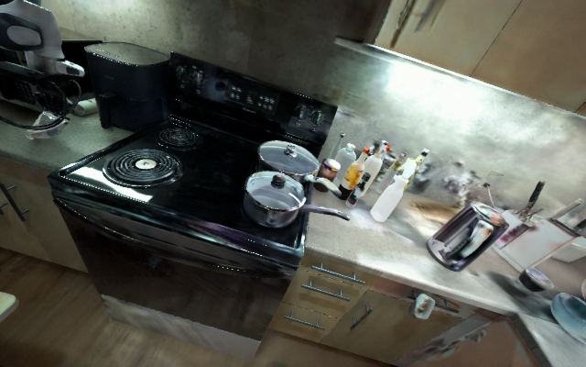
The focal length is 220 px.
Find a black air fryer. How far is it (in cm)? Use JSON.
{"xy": [116, 74], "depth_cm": 83.9}
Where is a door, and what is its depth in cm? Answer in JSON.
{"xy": [381, 314], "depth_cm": 94.2}
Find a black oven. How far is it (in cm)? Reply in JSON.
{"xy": [104, 247], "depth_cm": 74.5}
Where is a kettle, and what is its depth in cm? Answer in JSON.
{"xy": [479, 223], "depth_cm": 72.3}
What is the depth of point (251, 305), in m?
0.81
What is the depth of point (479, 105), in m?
0.96
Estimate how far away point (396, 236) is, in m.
0.90
